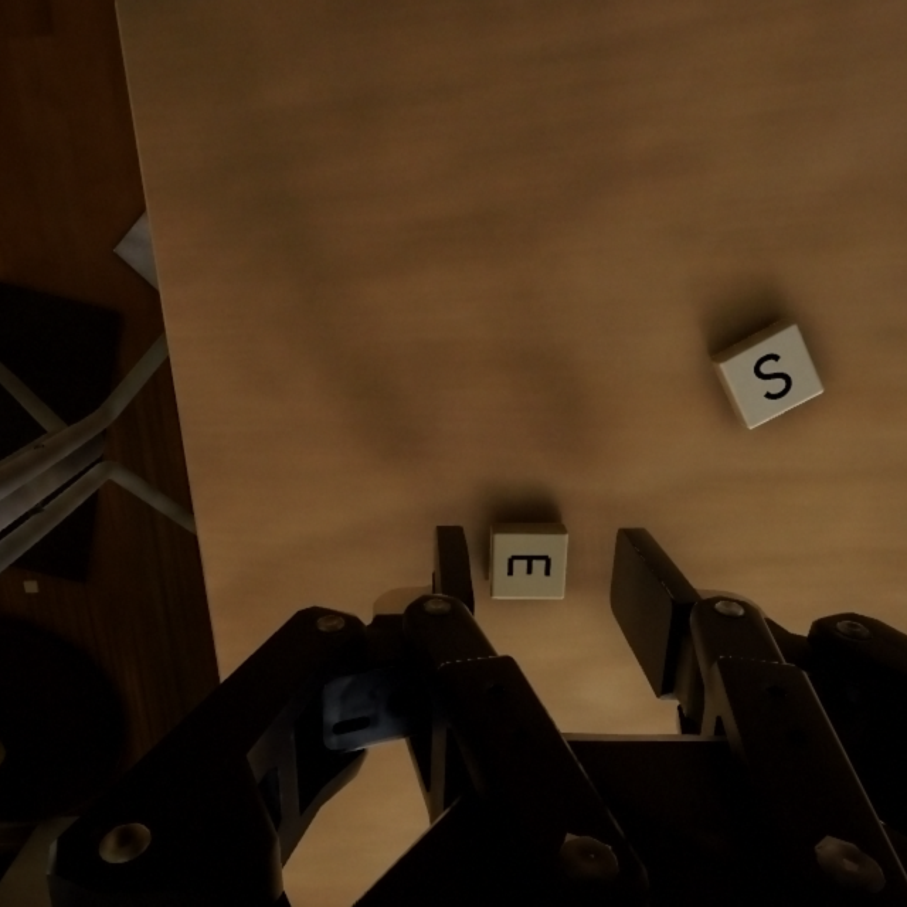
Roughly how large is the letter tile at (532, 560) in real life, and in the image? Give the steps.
Real size ≈ 1.9 cm
Edges: (490, 560), (566, 560)
Apparent size = 566 - 490 = 76 px
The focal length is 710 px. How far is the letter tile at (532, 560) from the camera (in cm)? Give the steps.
Distance = focal length × real size / apparent size = 710 × 1.9 / 76 = 17.8 cm
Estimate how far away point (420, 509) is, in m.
0.182
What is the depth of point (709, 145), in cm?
15.5
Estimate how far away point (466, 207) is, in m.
0.160
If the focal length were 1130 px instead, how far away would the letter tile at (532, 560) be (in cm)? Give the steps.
Distance = focal length × real size / apparent size = 1130 × 1.9 / 76 = 28.2 cm
